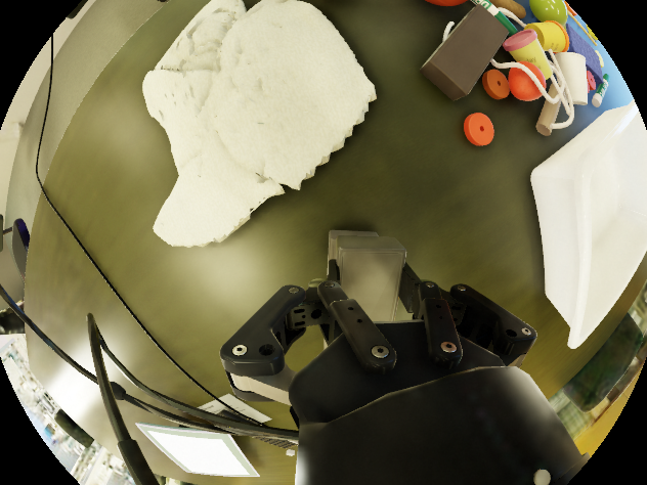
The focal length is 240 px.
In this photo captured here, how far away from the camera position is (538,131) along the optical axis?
179 millimetres

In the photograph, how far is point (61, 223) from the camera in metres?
0.221

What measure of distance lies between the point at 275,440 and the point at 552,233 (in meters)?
0.555

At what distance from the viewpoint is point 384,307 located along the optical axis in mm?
162

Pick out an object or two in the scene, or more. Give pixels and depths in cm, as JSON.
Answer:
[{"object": "white plastic bin", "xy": [579, 210], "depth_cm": 11.3}, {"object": "tablet", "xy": [224, 460], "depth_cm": 34.1}, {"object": "dark block", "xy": [483, 42], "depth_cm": 13.3}, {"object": "white towel", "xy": [301, 106], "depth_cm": 16.1}]

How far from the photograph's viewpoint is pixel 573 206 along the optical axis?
0.431ft

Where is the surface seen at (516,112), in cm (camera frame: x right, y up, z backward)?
(22.2, 15.0, -17.7)

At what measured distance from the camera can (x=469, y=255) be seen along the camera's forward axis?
231mm

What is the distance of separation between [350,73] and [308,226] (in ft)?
0.473

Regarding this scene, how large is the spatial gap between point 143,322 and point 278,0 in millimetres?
435

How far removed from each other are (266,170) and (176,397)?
46.4 centimetres

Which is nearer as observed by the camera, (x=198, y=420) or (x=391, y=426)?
(x=391, y=426)

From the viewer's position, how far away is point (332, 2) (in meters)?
0.149

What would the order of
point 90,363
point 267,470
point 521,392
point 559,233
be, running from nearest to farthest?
point 521,392 → point 559,233 → point 90,363 → point 267,470

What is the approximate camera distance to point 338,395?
0.060 m

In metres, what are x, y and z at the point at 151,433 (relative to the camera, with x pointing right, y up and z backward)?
(-0.339, -0.375, -0.264)

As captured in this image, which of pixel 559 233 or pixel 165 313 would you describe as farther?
pixel 165 313

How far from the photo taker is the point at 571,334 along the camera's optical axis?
160 mm
